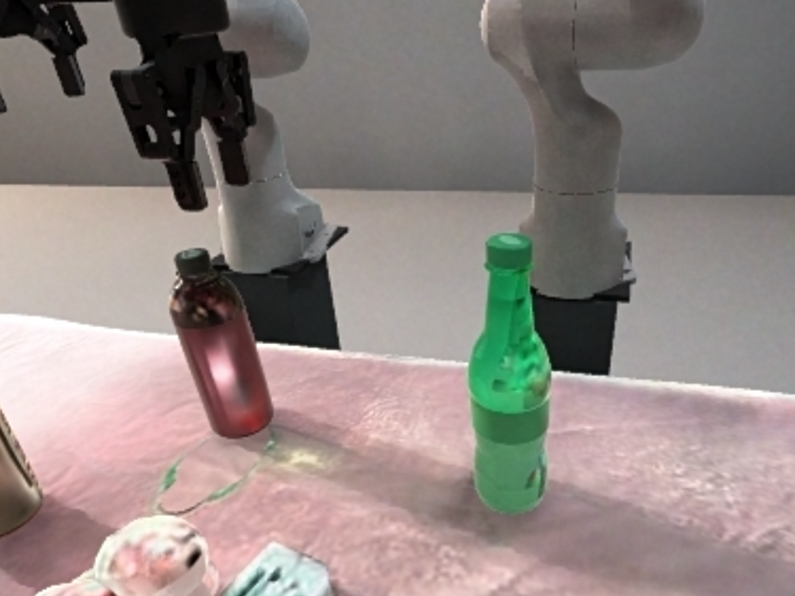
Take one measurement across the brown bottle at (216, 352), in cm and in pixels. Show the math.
Actual span ≈ 6.3 cm
Endpoints: (186, 363), (254, 340)
Span in pixels = √((254 - 186)² + (363 - 340)²) = 72 px
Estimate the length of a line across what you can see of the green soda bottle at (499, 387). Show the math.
Actual span ≈ 5.9 cm
Endpoints: (468, 387), (551, 387)
Span in pixels = 551 - 468 = 83 px
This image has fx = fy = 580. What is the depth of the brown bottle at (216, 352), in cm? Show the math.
Depth = focal length · actual span / span in pixels = 580 · 6.3 / 72 = 50.8 cm
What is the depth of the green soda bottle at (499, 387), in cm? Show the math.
Depth = focal length · actual span / span in pixels = 580 · 5.9 / 83 = 41.2 cm
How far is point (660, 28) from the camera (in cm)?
61.9
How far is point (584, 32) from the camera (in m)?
0.650
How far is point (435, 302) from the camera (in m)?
2.403
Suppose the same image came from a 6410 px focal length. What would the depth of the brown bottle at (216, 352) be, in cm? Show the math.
Depth = focal length · actual span / span in pixels = 6410 · 6.3 / 72 = 560.9 cm
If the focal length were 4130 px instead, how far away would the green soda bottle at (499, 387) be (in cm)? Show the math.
Depth = focal length · actual span / span in pixels = 4130 · 5.9 / 83 = 293.6 cm
